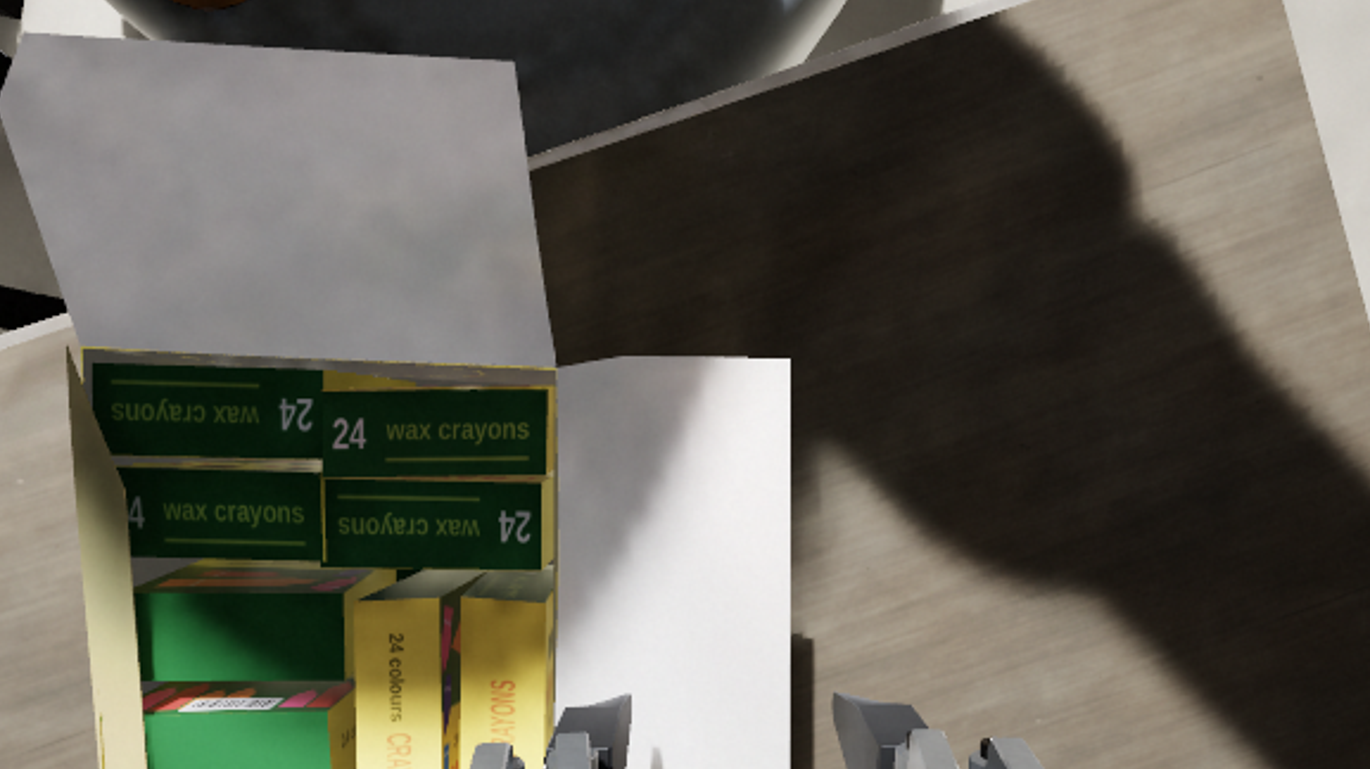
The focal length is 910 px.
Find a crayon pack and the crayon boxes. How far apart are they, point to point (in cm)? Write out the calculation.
Crayon pack: at (283, 428), depth: about 28.0 cm
Crayon boxes: at (442, 449), depth: about 27.9 cm
Offset across the image: about 5.0 cm
Depth offset = 28.0 - 27.9 = 0.1 cm
Straight-line distance = sqrt(offset across the image^2 + depth offset^2) = sqrt(5.0^2 + 0.1^2) = 5.0 cm
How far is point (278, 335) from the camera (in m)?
0.272
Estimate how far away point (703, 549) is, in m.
0.249
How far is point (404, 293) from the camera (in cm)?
26.6
